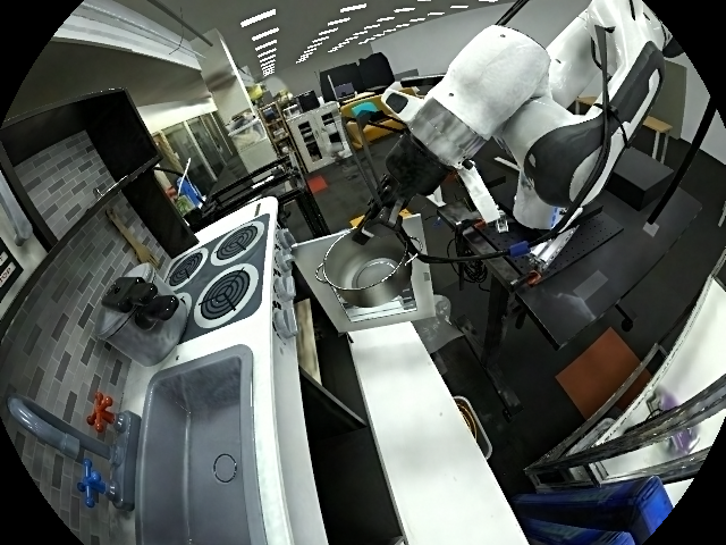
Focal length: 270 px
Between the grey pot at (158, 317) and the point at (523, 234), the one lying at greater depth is the point at (523, 234).
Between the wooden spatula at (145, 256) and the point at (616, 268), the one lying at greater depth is the point at (616, 268).
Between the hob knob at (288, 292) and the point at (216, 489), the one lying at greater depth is the hob knob at (288, 292).
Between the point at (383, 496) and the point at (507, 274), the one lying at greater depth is the point at (507, 274).
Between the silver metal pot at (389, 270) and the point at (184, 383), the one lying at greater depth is the silver metal pot at (389, 270).
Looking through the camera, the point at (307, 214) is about 675 millimetres away.
